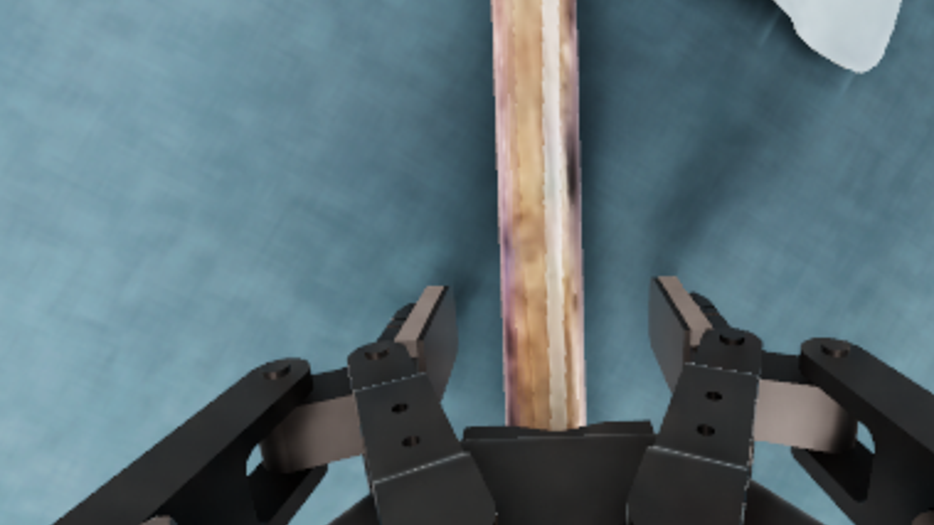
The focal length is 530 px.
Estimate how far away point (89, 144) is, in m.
0.151
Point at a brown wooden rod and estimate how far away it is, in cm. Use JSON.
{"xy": [531, 25], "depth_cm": 14.0}
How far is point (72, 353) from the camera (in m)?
0.154
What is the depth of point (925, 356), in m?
0.190
